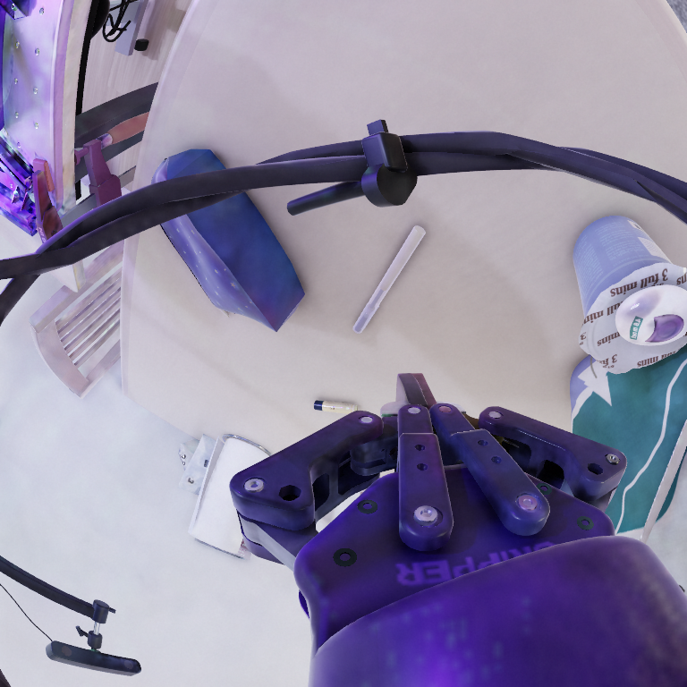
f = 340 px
Q: Report the depth value at the white egg-shaped container seen at 648,308. (in centimeters) Format: JSON
A: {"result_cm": 12.5}
Q: Say how much deeper the chair seen at 48,343 sits than the dark blue starry pouch seen at 252,289. (in centimeters) Format: JSON
A: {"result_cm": 28.8}
Q: distance camera the thin pen seen at 387,284
(in centimeters) Format: JSON
A: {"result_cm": 29.2}
Q: How much distance separates the camera from pixel 560,553? (in centimeters) Format: JSON
A: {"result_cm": 3.2}
Q: The chair seen at 48,343 and the thin pen seen at 387,284: distance? (in centimeters) Format: JSON
A: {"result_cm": 78.0}
Q: Camera distance of pixel 466,205? (in centimeters) Format: JSON
A: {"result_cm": 22.4}
Q: Which one's nearer, pixel 128,276 or pixel 680,253? Format: JSON
A: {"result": "pixel 680,253"}
